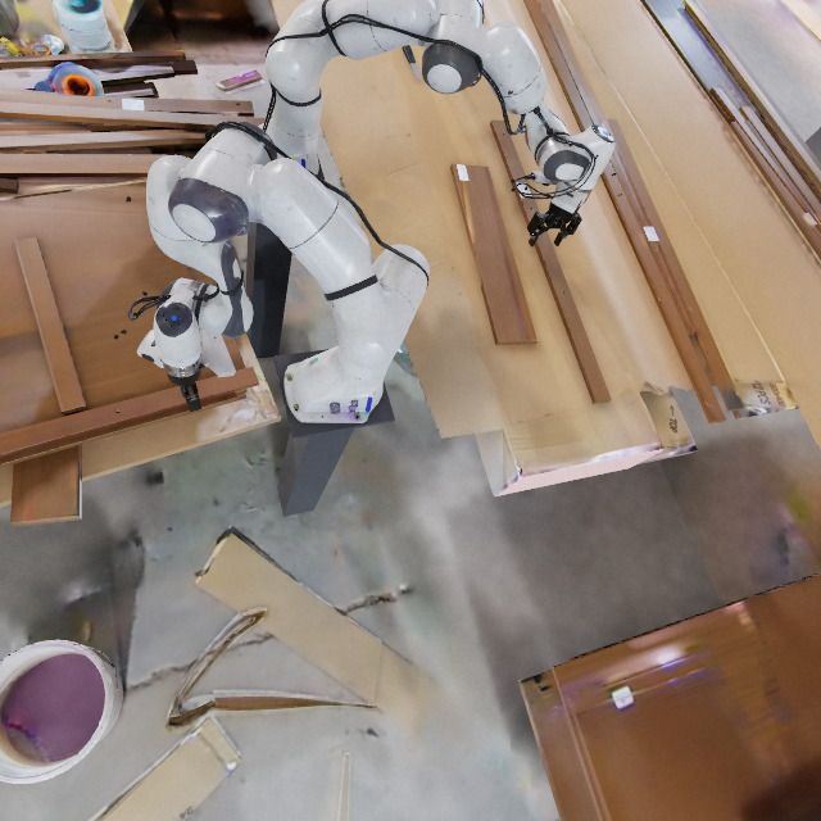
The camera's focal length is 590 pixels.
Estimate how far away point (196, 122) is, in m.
1.759
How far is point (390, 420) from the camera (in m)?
1.342
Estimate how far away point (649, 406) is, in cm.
173.4
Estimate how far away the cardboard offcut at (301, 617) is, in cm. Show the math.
Actual size ≈ 68.0 cm
Edges: (214, 559), (378, 670)
Apparent size = √((378 − 214)² + (670 − 559)²) = 198 px
Distance from the camera = focal length × actual size / apparent size = 590 × 68.0 / 198 = 202.6 cm
